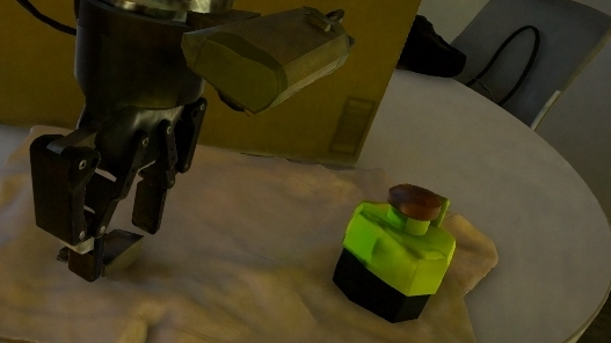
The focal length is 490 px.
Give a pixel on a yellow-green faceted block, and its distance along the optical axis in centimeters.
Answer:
[386,262], 36.4 centimeters

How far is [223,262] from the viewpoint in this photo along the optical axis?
37.7cm

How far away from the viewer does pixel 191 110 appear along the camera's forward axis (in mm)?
329

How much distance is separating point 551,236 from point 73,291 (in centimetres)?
54.4

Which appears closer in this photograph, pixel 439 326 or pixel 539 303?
pixel 439 326

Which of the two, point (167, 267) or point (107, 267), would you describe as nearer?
point (107, 267)

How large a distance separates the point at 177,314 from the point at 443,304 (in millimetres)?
219

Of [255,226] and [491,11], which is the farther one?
[491,11]

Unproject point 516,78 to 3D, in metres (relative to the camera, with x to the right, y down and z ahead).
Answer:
(0.539, -0.243, 1.320)

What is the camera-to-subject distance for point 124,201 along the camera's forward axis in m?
0.412

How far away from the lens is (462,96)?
111.4 centimetres

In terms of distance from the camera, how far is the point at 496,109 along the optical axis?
43.25 inches

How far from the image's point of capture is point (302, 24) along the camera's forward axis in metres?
0.265

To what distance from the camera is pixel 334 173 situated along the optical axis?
0.565 metres

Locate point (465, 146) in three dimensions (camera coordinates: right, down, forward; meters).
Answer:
(0.257, -0.041, 0.826)

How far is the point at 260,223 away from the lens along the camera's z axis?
451 millimetres

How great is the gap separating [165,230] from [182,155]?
0.079 metres

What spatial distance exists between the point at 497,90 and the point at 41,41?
1198mm
